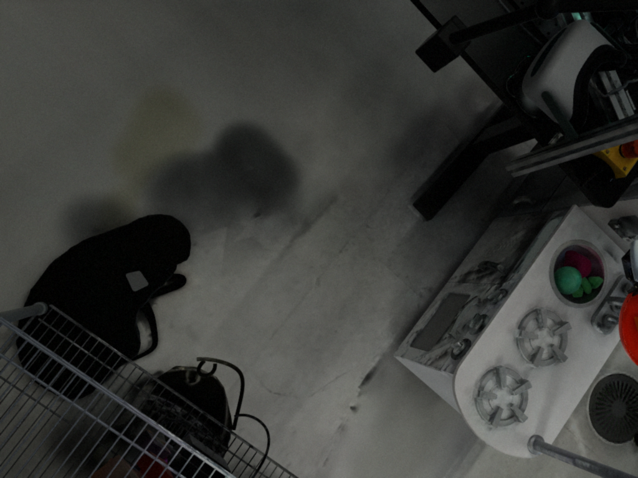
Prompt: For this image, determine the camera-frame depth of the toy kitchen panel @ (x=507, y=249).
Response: 1.66 meters.

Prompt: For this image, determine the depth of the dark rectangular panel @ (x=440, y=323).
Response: 1.67 meters.

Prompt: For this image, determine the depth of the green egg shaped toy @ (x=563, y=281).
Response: 1.48 meters.

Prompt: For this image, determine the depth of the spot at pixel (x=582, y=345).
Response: 1.50 meters.

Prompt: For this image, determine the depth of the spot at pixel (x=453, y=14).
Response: 1.16 meters.

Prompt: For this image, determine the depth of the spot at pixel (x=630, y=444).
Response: 2.05 meters.

